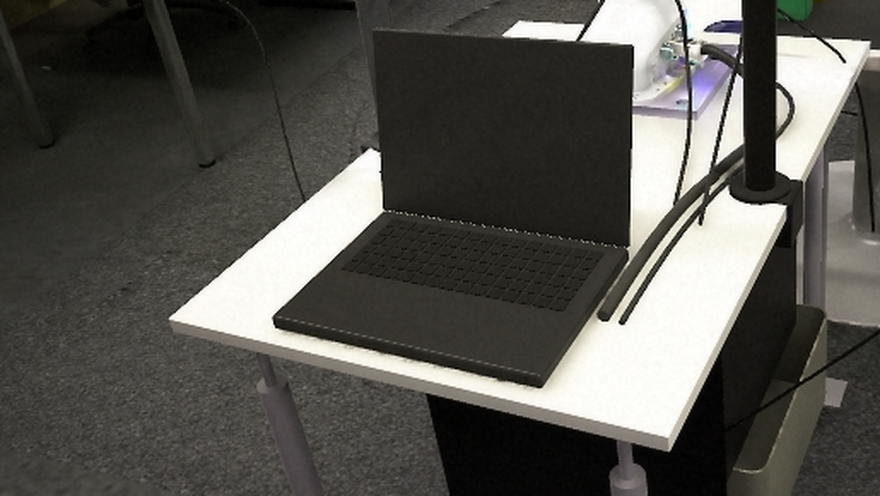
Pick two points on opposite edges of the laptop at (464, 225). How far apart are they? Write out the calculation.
Real size ~ 37.3 cm
Edge pixels: (433, 364), (507, 35)
Apparent size = sqrt((507 - 433)**2 + (364 - 35)**2) = 337 px
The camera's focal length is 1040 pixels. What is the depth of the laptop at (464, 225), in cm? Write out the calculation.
Depth = focal length * real size / apparent size = 1040 * 37.3 / 337 = 115.1 cm
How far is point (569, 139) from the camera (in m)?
1.148
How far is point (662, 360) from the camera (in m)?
1.016
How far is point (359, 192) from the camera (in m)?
1.386
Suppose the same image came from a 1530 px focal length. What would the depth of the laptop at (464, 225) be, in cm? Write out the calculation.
Depth = focal length * real size / apparent size = 1530 * 37.3 / 337 = 169.3 cm
